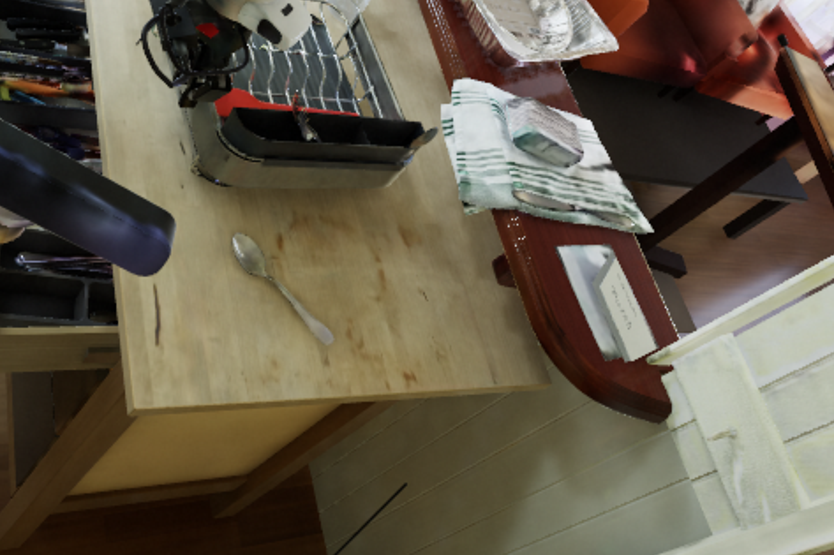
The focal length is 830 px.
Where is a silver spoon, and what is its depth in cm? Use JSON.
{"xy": [253, 266], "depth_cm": 112.4}
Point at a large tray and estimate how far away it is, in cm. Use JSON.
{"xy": [588, 23], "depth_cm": 158.2}
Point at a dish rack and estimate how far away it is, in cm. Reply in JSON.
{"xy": [367, 59], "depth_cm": 135.5}
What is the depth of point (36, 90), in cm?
128.2
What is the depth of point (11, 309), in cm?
111.3
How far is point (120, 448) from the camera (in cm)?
137.1
